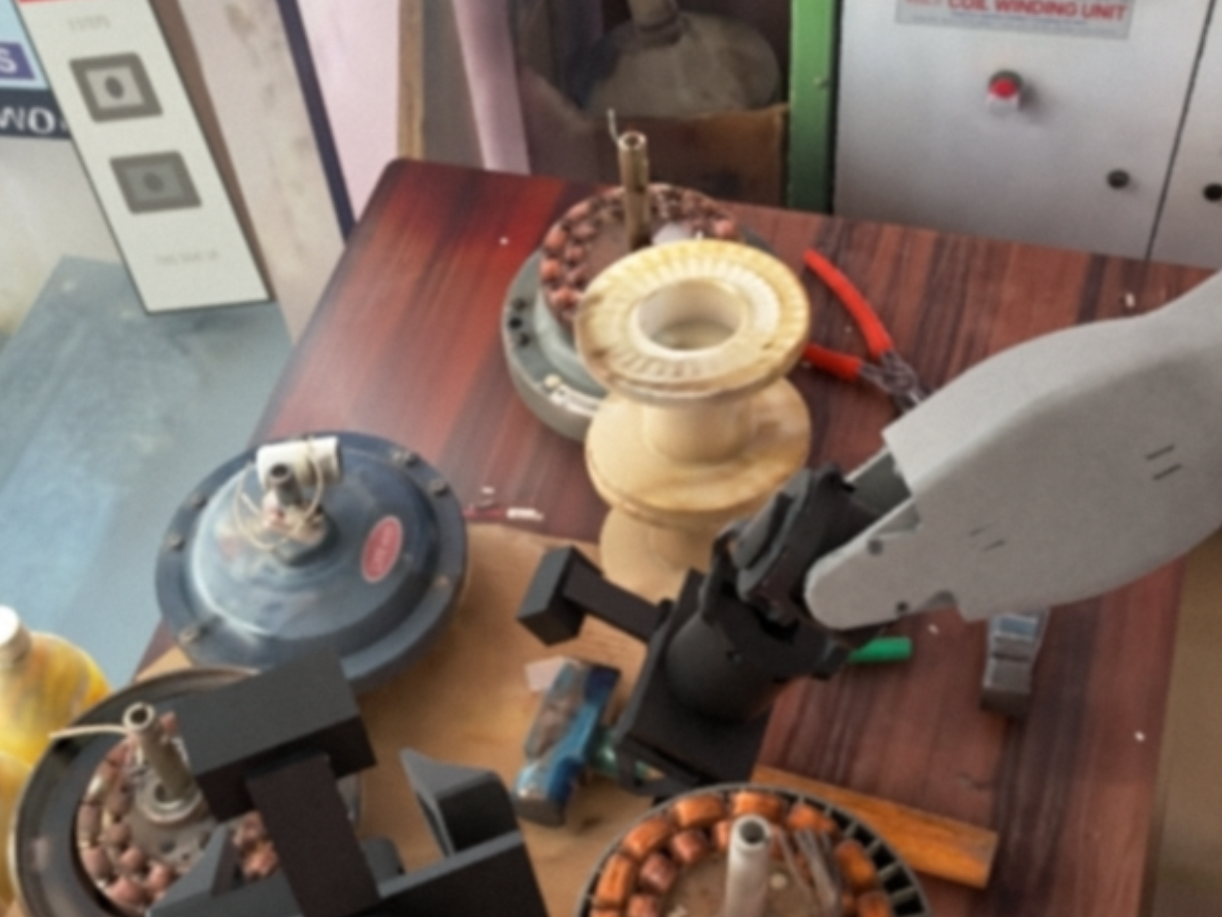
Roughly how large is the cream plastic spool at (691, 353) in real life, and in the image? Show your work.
True size ≈ 15.2 cm
Edge pixels: (691, 240), (691, 520)
Size in pixels = 520 − 240 = 280 px
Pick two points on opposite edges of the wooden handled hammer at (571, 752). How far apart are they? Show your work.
True size ≈ 10.0 cm
Edge pixels: (551, 828), (596, 663)
Size in pixels = √((596 − 551)² + (828 − 663)²) = 171 px
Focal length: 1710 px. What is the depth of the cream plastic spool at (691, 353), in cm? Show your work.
Distance from the camera = focal length × true size ÷ size in pixels = 1710 × 15.2 ÷ 280 = 92.8 cm
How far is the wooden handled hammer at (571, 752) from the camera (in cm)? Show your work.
Distance from the camera = focal length × true size ÷ size in pixels = 1710 × 10.0 ÷ 171 = 100.0 cm
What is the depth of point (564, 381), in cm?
106.3
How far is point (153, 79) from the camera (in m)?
2.066
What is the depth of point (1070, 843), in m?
0.922
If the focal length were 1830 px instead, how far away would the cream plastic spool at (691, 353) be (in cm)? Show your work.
Distance from the camera = focal length × true size ÷ size in pixels = 1830 × 15.2 ÷ 280 = 99.3 cm
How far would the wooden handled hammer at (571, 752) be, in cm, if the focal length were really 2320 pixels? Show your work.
Distance from the camera = focal length × true size ÷ size in pixels = 2320 × 10.0 ÷ 171 = 135.7 cm
